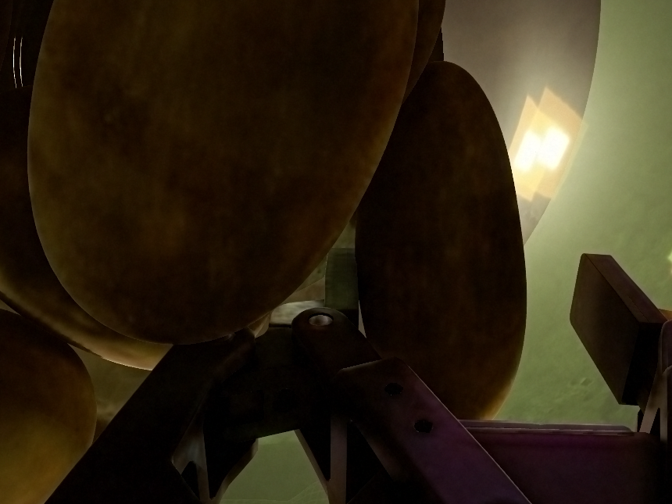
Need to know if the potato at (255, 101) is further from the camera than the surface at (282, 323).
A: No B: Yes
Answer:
A
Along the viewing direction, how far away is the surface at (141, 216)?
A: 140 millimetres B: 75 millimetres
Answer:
B
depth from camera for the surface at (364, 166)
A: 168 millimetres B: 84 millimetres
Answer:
B
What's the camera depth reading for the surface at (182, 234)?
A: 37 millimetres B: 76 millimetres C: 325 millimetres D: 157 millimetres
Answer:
B
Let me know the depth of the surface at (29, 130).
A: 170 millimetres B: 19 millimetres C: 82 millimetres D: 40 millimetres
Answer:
C
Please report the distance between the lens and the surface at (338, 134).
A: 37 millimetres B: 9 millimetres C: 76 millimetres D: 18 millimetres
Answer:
C
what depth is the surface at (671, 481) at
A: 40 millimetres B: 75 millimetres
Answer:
B
